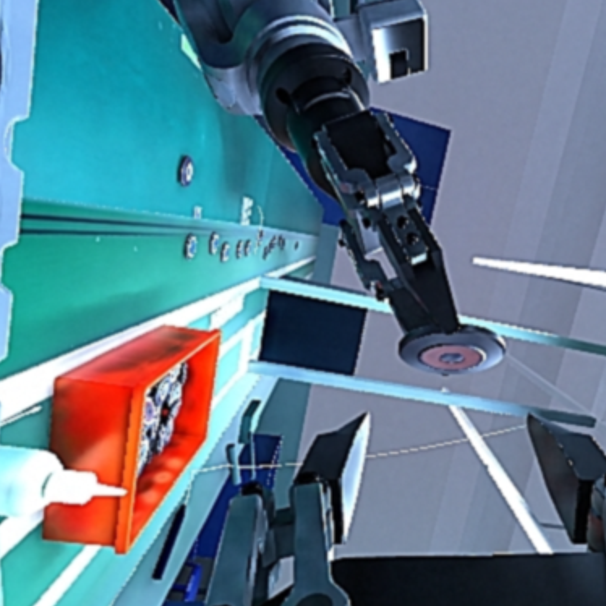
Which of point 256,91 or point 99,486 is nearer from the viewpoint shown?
point 256,91

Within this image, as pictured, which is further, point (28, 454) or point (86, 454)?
point (86, 454)

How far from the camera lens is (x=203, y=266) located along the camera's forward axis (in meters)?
1.048

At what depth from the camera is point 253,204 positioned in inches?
55.47

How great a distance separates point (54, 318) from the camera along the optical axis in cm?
56.8

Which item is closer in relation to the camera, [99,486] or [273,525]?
[273,525]

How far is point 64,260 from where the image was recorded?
0.567 metres

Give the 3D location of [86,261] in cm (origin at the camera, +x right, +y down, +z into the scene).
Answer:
(-22.6, -4.2, 61.0)

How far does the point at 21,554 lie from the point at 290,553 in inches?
23.45

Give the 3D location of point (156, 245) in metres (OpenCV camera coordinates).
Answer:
(-0.201, -0.083, 0.793)

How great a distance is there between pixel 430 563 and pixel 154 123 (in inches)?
28.56

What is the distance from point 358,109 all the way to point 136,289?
0.556 m

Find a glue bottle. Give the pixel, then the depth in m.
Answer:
(18,488), 0.411 m

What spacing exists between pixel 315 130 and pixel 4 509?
14.78 inches

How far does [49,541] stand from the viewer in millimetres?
633

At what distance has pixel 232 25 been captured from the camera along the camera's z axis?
334 millimetres

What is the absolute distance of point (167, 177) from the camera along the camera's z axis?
0.786 meters

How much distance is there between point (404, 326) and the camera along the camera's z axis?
23.9 cm
